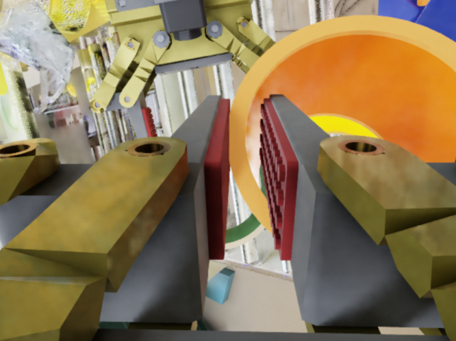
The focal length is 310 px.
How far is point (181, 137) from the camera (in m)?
0.063
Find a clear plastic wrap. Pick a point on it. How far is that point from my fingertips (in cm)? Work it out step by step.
Where the fingertips would meet: pixel (245, 130), depth ≈ 10.6 cm
Clear plastic wrap: pixel (9, 29), depth ≈ 35.3 cm
Ahead = object depth - fingertip depth = 35.3 - 10.6 = 24.7 cm
Right of the fingertips ≈ -25.4 cm
Down from the fingertips ≈ -14.6 cm
Total distance = √(ahead² + right² + down²) = √(24.7² + (-25.4)² + (-14.6)²) = 38.3 cm
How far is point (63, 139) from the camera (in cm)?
102.7
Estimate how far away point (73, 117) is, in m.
0.947
